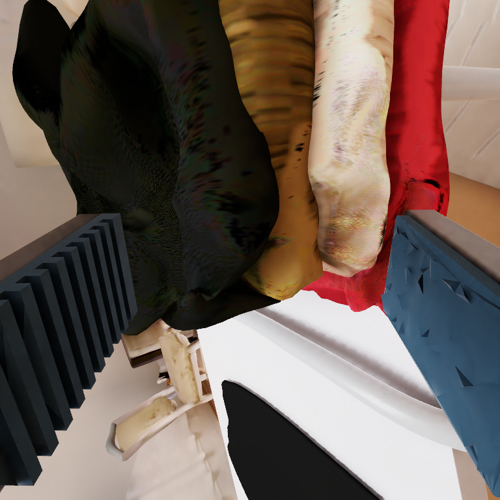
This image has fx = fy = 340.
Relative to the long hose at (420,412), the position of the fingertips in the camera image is higher.
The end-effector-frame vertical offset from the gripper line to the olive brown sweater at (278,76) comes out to 4.4 cm up.
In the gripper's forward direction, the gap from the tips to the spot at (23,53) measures 30.6 cm.
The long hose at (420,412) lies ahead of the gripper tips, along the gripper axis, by 12.4 cm.
